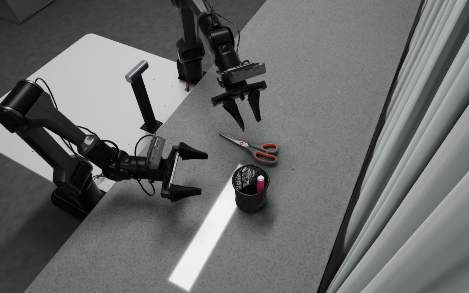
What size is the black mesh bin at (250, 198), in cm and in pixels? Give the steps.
Physical size ≈ 13.0 cm
Edge pixels: (250, 164), (250, 213)
Size in pixels = 213 - 164 = 49 px
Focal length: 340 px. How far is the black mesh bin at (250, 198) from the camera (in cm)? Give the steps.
Distance = focal length · physical size / size in pixels = 340 · 13.0 / 49 = 90.2 cm
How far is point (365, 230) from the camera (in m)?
0.578
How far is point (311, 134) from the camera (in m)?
1.052
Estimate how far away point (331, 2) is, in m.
1.492
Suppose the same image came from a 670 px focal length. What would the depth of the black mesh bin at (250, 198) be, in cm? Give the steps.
Distance = focal length · physical size / size in pixels = 670 · 13.0 / 49 = 177.8 cm
